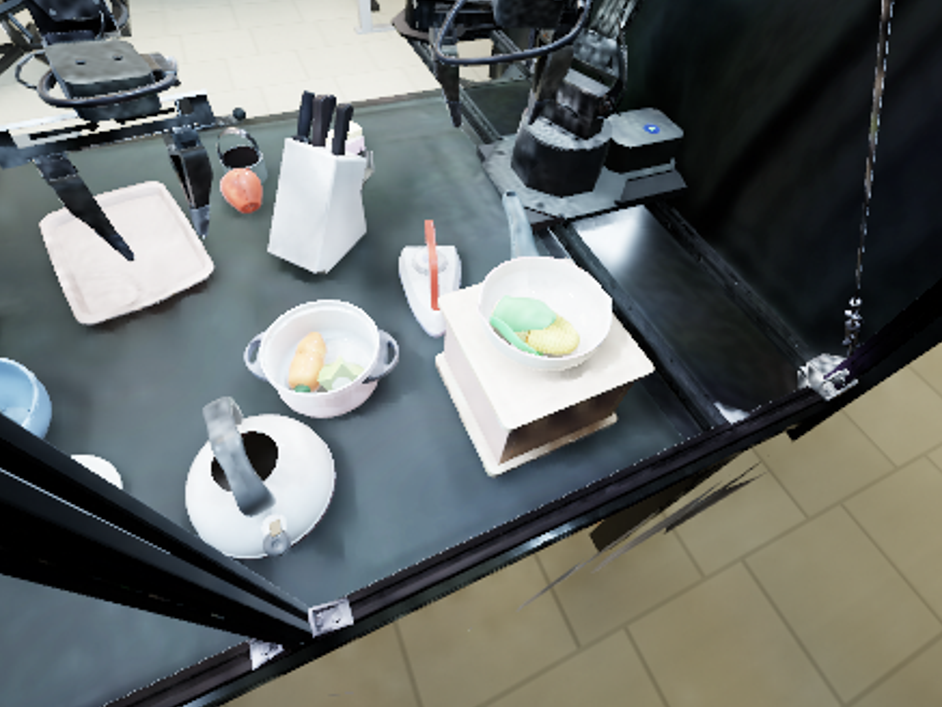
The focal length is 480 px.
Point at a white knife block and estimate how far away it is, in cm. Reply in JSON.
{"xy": [309, 223], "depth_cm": 56.5}
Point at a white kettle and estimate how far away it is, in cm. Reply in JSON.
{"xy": [233, 483], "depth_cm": 34.2}
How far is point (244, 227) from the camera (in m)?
0.65
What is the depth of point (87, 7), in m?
0.33
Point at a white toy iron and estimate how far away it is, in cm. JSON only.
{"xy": [423, 270], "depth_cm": 58.0}
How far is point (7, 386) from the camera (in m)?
0.47
